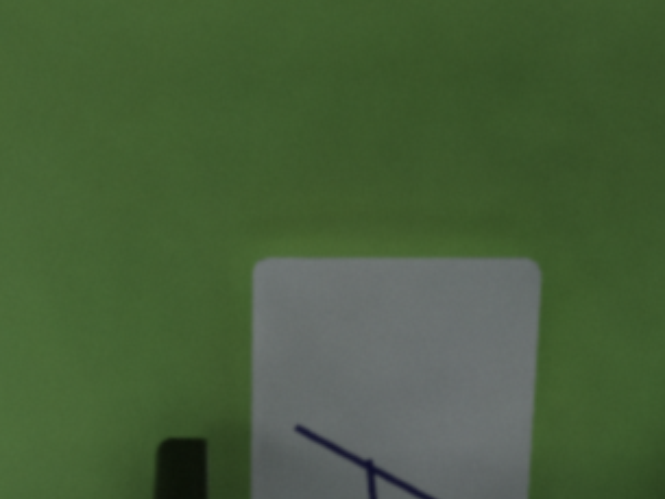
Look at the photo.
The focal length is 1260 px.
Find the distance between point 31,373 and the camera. 0.164 m.
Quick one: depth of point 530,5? 0.158 m.
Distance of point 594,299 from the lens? 0.168 m.
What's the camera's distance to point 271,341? 0.164 m.
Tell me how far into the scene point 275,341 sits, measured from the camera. 0.164 m.
